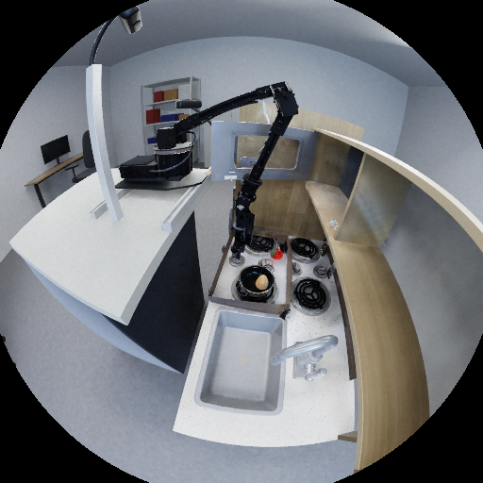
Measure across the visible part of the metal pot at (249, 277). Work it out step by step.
Actual size: about 9.9 cm
Opposite edges: (238, 280), (274, 280)
Size in the image = 274 - 238 = 36 px
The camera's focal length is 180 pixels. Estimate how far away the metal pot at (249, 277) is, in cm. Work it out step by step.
Distance = focal length * actual size / size in the image = 180 * 9.9 / 36 = 49.5 cm
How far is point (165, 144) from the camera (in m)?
0.312
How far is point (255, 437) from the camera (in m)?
0.197
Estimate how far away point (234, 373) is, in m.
0.362
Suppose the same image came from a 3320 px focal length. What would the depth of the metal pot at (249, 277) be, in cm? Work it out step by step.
Distance = focal length * actual size / size in the image = 3320 * 9.9 / 36 = 913.0 cm
